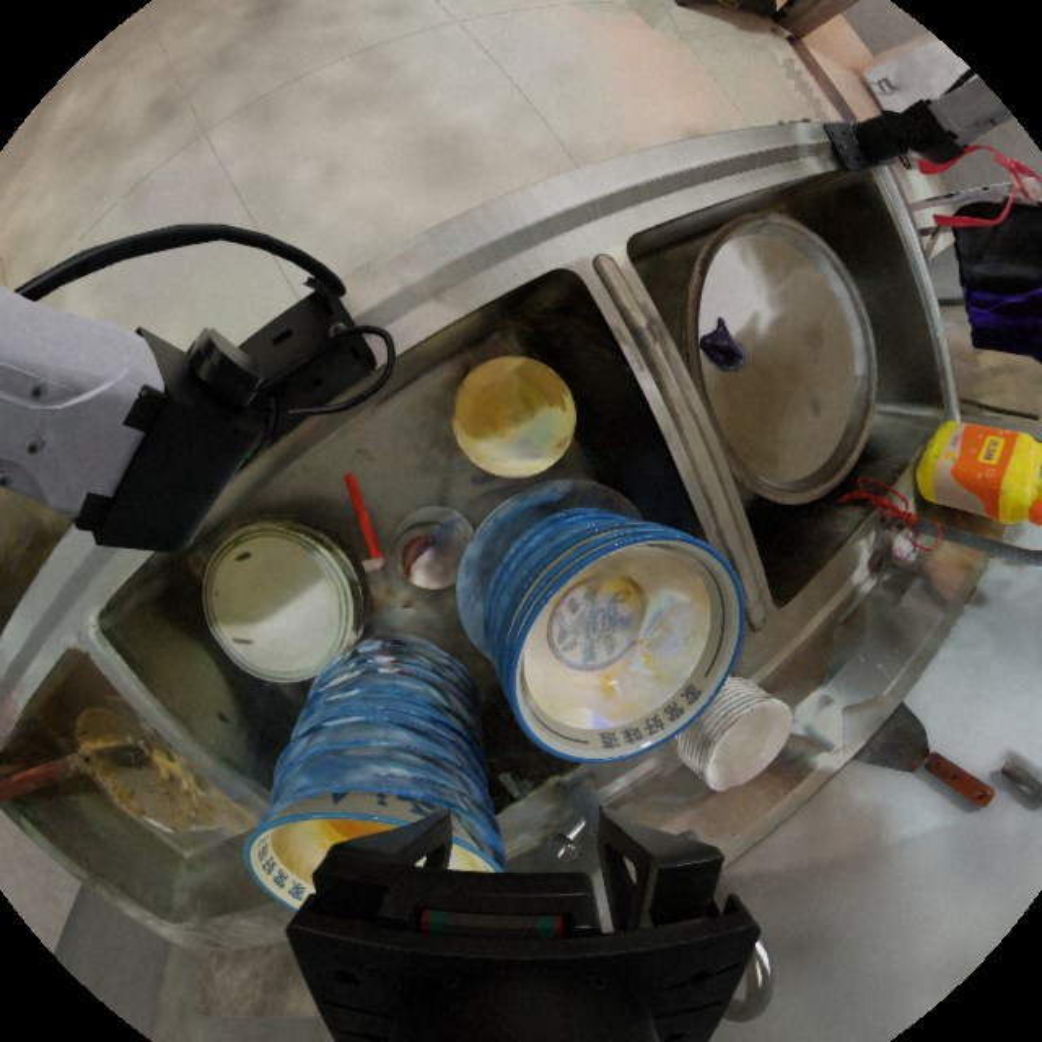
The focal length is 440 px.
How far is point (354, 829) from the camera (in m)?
0.309
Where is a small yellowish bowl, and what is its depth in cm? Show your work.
Position in the image: (521, 419)
Endpoints: (458, 389), (568, 444)
Size in the image = √((568 − 458)² + (444 − 389)²) = 123 px
Real size ≈ 11.4 cm
Depth = focal length × real size / size in the image = 440 × 11.4 / 123 = 40.8 cm
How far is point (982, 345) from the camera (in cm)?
39.7
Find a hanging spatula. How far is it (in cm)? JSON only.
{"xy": [897, 735], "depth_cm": 30.6}
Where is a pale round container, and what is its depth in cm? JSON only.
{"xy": [279, 630], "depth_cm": 43.5}
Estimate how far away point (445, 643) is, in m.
0.552
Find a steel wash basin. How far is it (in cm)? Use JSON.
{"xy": [774, 422], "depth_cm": 49.9}
